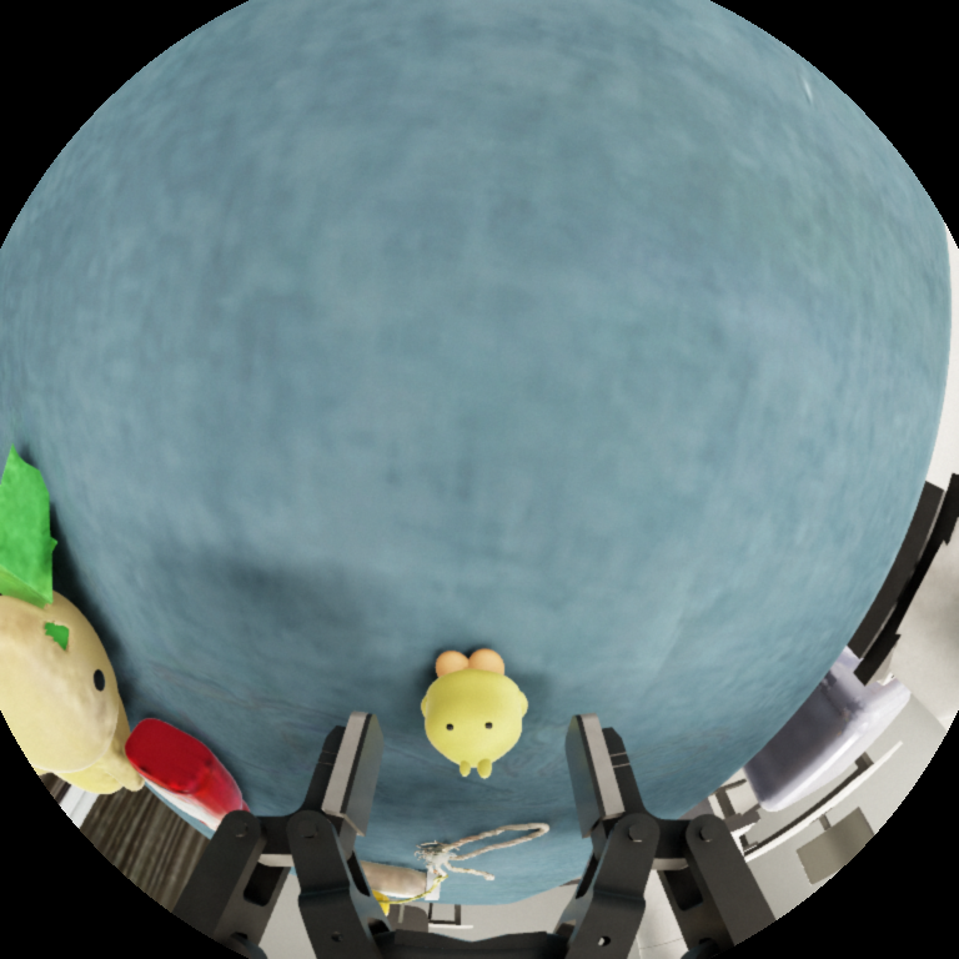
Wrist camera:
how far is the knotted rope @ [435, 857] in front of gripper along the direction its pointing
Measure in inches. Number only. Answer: 0.5
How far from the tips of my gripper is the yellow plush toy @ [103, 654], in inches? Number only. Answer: 8.1
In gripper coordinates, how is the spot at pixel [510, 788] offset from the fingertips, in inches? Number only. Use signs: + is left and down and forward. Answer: [-0.7, 4.1, 1.0]
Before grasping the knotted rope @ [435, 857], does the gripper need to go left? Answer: yes
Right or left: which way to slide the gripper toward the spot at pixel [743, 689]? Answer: right
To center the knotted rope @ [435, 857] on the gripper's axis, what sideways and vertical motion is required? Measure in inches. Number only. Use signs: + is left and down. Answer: [1.4, 9.9]
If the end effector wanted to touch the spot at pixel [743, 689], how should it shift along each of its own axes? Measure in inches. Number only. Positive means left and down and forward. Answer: [-5.4, 1.4, 1.0]
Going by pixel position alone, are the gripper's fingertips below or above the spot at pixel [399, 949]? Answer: above
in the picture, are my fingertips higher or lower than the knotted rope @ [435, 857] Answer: higher
